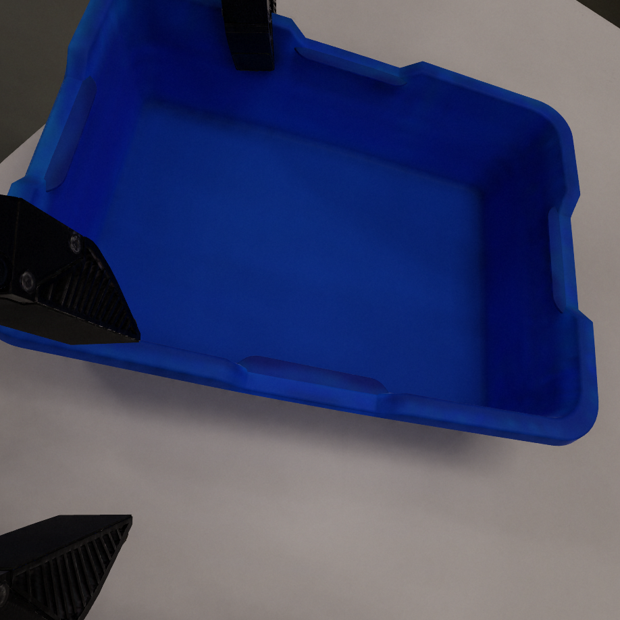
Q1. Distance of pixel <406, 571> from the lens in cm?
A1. approximately 31.4 cm

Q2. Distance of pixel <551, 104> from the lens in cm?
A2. approximately 49.3 cm

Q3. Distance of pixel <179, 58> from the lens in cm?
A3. approximately 35.4 cm

